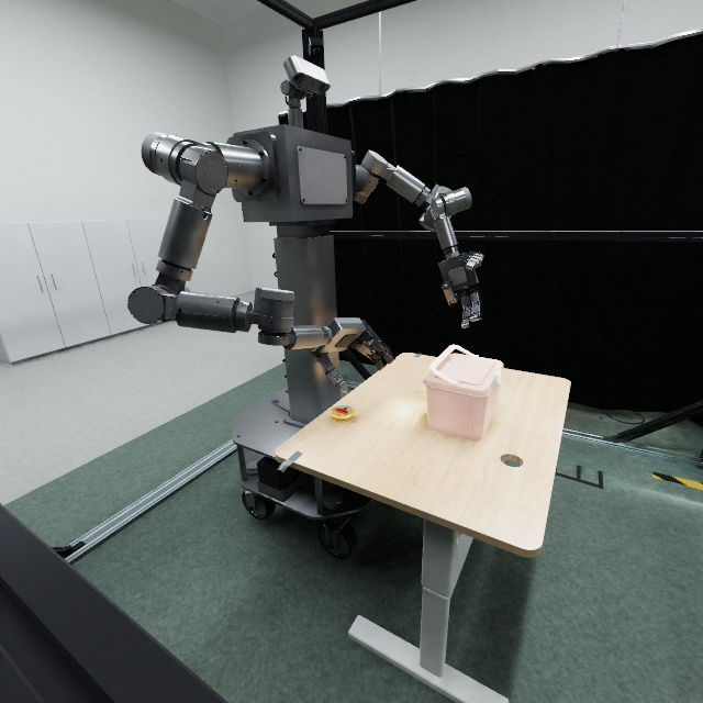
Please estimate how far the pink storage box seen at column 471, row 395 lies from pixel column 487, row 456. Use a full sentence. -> A string stretched from the pink storage box seen at column 471, row 395 to pixel column 487, row 456 would measure 143mm.
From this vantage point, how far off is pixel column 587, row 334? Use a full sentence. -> Along the camera's viewing axis, pixel column 587, row 334 is 2088mm out.
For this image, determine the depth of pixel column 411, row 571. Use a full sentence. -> The range from the camera to pixel column 411, row 571 is 1258mm.
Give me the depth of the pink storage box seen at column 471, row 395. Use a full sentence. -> Seen from the camera, the pink storage box seen at column 471, row 395 lies at a depth of 909mm.
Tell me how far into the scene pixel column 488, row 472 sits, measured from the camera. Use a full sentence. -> The picture puts pixel column 488, row 472 at a depth of 838mm.
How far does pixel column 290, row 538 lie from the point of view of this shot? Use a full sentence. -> In camera coordinates, pixel column 290, row 538 has a depth of 1400mm.
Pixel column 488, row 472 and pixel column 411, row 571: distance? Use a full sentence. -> The Euclidean distance from pixel column 488, row 472 to pixel column 411, row 571 measures 629mm.
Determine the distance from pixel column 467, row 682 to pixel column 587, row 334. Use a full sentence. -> The segment joining pixel column 467, row 682 and pixel column 587, row 334 has a length of 1768mm.
